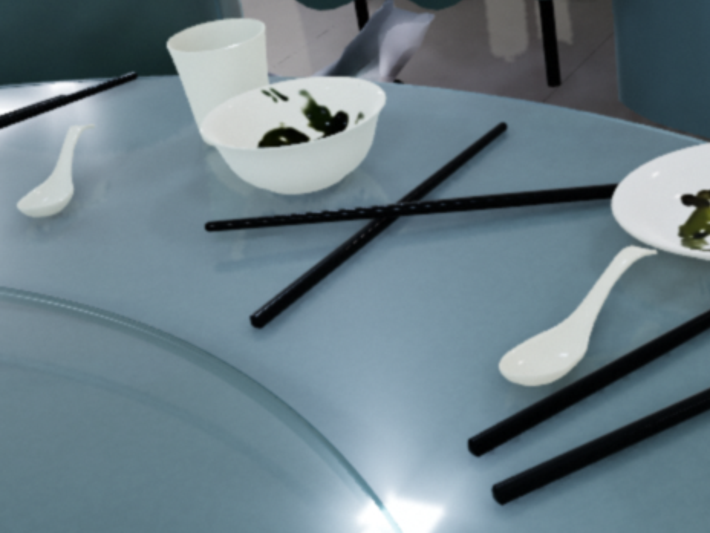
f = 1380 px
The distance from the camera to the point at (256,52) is 0.934 m.
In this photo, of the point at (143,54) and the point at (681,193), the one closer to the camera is the point at (681,193).
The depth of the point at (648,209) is 0.745 m.
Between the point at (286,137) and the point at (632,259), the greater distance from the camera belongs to the point at (286,137).
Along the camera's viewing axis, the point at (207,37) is 0.977 m out.
